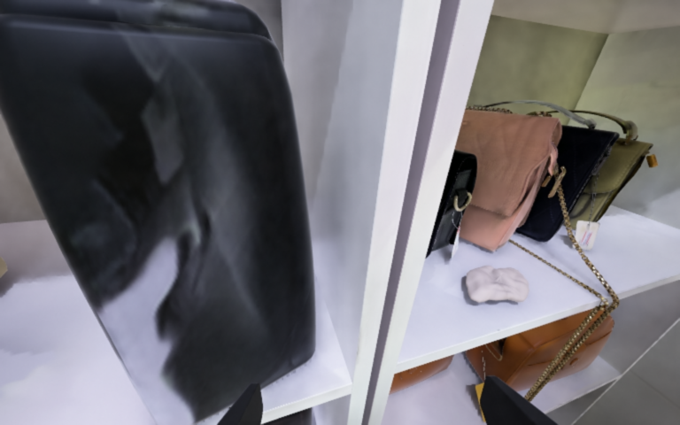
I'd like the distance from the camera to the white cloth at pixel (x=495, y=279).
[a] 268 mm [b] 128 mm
[a]
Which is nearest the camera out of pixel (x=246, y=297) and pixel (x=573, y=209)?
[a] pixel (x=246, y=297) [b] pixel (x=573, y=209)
[a]
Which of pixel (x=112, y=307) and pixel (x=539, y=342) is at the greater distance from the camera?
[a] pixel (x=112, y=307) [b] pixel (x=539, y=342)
[b]
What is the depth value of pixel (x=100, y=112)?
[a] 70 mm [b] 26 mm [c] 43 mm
[a]
